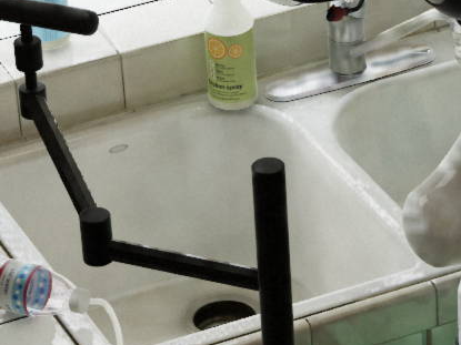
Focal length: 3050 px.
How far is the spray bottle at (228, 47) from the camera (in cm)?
404.6
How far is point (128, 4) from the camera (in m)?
4.17
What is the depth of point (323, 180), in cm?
399.0
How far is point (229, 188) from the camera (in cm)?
416.2
